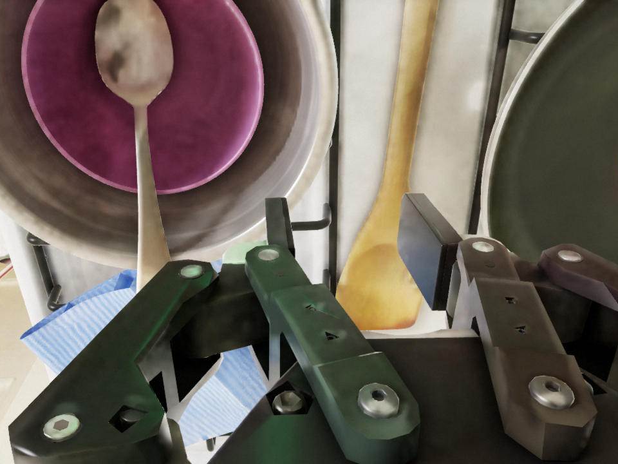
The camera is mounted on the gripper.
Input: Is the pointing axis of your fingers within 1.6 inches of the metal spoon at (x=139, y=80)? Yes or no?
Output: no
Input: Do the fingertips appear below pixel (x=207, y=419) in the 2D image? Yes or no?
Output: no
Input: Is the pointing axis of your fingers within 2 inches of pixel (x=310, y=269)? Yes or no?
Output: no
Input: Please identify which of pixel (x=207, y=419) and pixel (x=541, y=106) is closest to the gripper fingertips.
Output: pixel (x=541, y=106)
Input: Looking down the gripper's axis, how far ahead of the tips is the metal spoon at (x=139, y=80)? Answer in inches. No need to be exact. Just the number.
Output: 6
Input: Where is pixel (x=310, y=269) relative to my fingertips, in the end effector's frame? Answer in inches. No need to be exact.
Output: right by 1, then down by 6, then forward by 9
